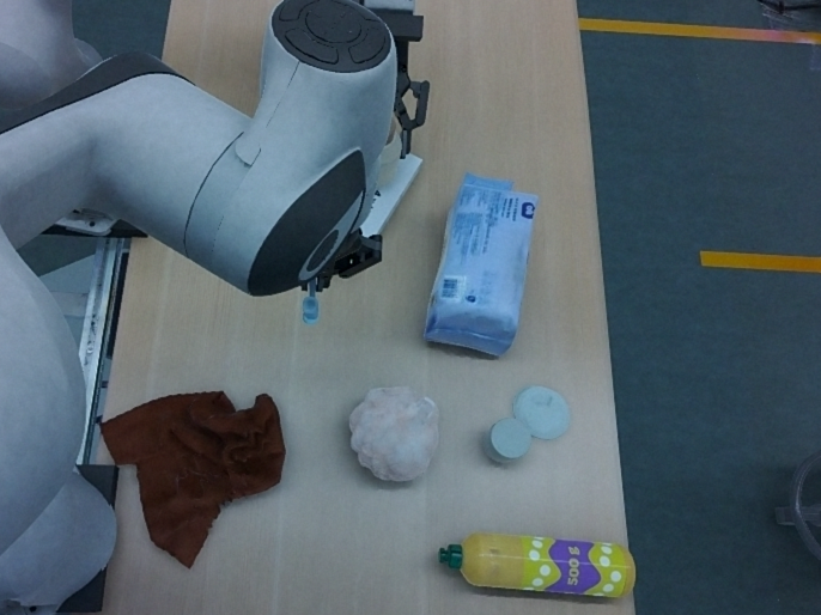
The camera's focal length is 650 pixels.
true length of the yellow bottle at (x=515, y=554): 20.8 centimeters.
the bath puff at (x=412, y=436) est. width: 10.7 centimeters.
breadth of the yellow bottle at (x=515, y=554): 6.1 centimeters.
